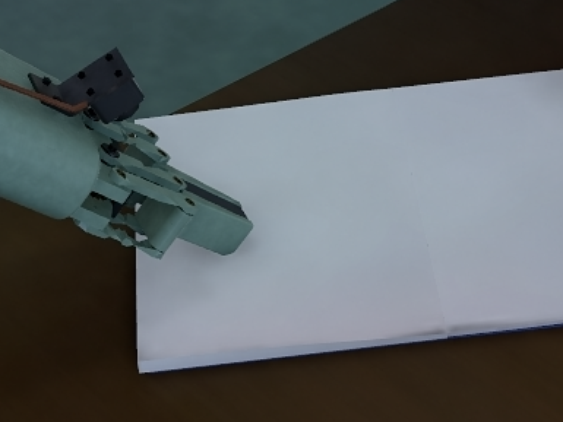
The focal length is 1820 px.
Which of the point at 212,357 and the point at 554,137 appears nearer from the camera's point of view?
the point at 212,357

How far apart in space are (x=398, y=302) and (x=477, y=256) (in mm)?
54

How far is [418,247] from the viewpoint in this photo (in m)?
0.944

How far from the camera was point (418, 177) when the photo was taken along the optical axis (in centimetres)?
99.1

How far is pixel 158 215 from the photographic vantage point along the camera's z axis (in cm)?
90.0

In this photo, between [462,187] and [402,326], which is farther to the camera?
[462,187]

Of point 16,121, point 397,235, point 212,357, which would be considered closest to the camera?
point 16,121

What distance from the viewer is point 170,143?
103.6 centimetres

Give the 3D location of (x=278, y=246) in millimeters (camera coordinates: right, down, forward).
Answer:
(-2, 18, 951)

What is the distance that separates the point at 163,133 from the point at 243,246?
0.121m

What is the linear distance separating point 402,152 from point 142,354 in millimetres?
207

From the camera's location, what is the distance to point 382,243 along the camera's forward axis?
948 millimetres

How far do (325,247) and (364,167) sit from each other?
72 mm

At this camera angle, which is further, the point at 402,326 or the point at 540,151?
the point at 540,151

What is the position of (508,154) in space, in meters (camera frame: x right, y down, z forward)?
(0.124, -0.031, 1.001)

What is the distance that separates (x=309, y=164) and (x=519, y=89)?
136mm

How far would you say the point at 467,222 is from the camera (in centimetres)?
95.7

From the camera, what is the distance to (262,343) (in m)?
0.890

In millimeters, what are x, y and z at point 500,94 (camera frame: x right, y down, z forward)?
(126, -67, 1047)

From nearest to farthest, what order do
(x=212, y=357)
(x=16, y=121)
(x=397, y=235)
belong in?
1. (x=16, y=121)
2. (x=212, y=357)
3. (x=397, y=235)

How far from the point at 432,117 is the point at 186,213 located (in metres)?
0.203

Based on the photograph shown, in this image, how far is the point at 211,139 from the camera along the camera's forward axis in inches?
40.78

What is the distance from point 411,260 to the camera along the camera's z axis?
0.936m
